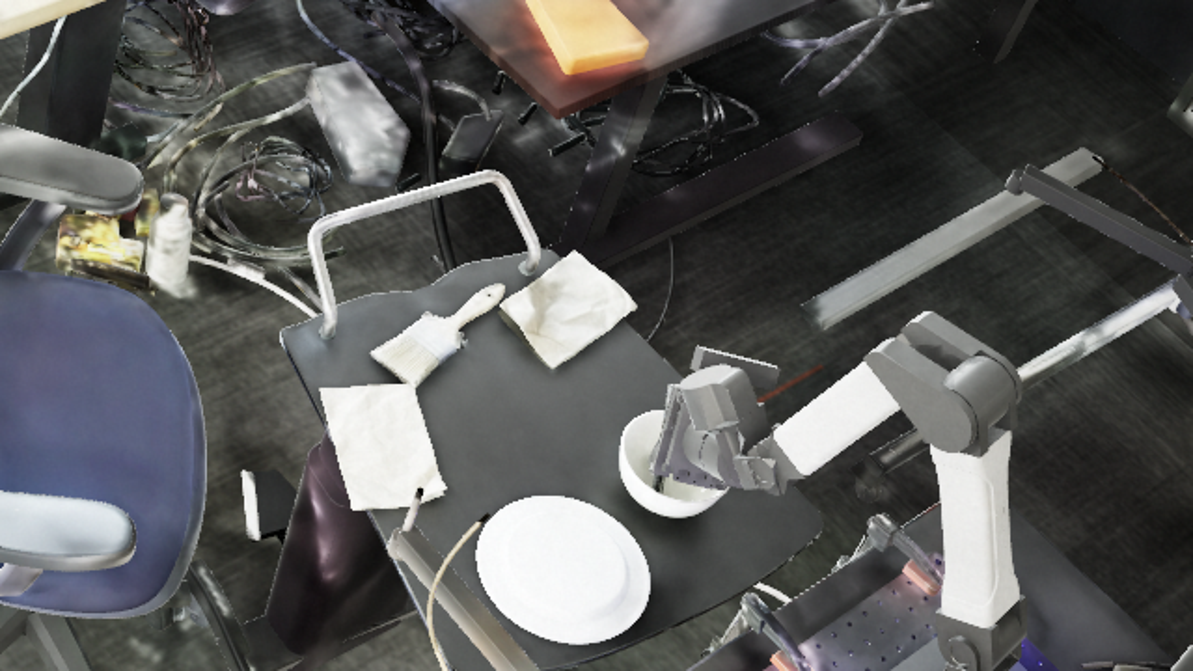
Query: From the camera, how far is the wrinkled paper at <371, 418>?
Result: 2.4 metres
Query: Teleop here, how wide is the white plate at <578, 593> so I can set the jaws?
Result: 0.2 metres
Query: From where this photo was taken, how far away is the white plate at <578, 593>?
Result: 2.4 metres
